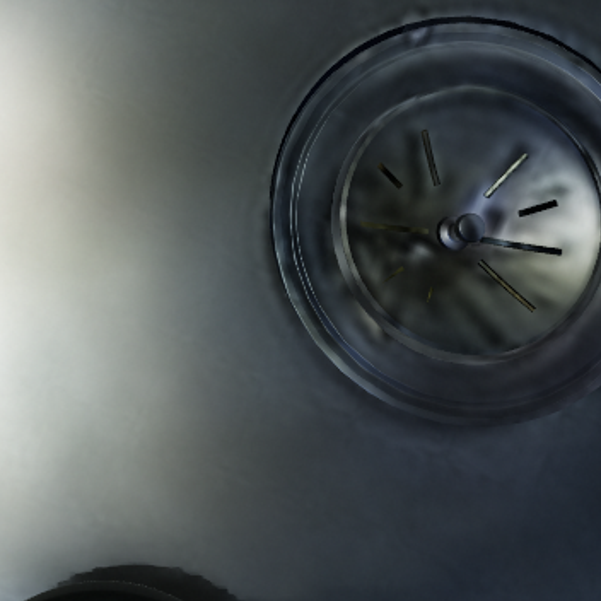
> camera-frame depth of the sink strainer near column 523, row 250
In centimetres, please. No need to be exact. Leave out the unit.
25
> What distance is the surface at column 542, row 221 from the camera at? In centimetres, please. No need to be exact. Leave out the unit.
25
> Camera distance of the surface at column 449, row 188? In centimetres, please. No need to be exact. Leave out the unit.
25
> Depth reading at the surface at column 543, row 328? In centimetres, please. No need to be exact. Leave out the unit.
24
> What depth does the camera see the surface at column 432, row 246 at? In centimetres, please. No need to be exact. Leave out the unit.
25
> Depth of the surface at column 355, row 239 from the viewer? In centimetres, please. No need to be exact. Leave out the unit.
23
